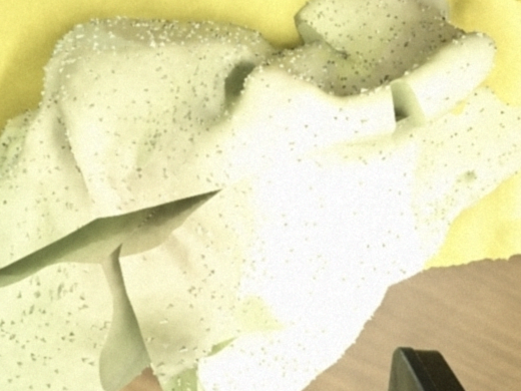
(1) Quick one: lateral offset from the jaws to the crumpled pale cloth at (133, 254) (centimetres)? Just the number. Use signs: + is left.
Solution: 0.4
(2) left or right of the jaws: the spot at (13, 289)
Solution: left
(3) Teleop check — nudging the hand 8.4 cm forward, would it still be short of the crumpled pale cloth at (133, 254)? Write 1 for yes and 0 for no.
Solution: 0
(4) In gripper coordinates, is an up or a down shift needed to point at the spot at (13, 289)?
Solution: down
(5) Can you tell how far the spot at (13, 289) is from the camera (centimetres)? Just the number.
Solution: 18.3
